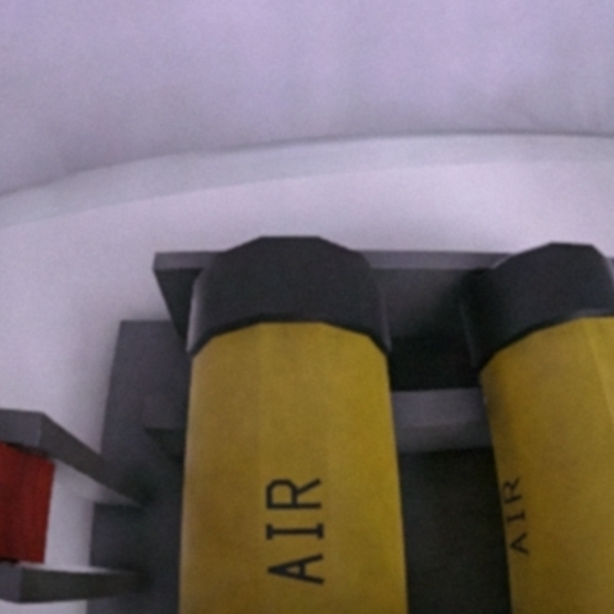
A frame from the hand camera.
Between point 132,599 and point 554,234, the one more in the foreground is point 132,599.
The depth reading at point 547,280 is 5.2 in.
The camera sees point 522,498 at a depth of 4.6 in.
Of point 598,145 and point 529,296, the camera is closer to point 529,296.
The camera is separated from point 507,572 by 5.8 in.
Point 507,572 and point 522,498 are 2.2 in apart.
